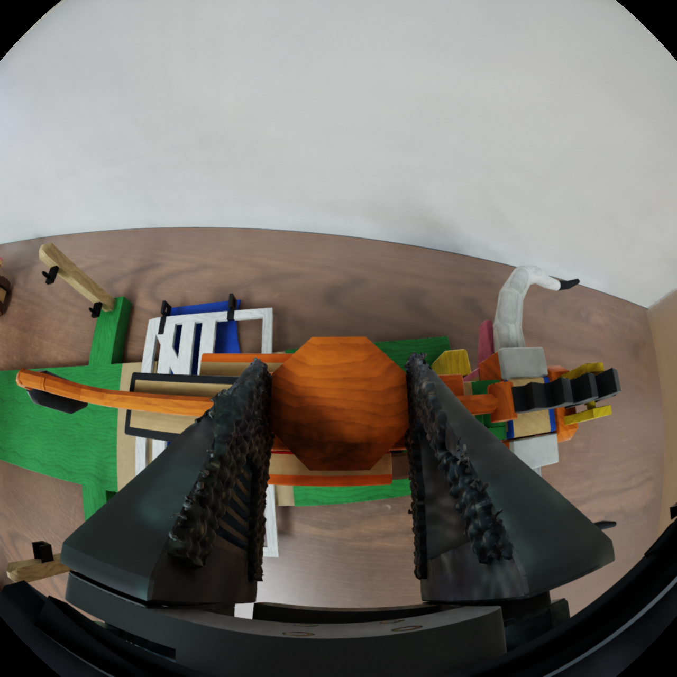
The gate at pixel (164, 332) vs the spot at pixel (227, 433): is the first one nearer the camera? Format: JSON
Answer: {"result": false}
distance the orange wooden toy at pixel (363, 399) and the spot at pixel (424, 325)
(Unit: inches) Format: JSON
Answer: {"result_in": 10.4}
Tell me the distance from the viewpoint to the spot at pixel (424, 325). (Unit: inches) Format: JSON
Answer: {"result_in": 13.1}
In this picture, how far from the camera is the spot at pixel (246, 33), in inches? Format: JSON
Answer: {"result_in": 5.6}
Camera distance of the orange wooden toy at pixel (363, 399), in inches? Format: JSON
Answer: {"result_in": 3.4}
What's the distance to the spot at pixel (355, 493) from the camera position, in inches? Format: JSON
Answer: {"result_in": 9.6}
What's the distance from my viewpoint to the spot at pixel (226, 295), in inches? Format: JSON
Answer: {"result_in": 13.6}
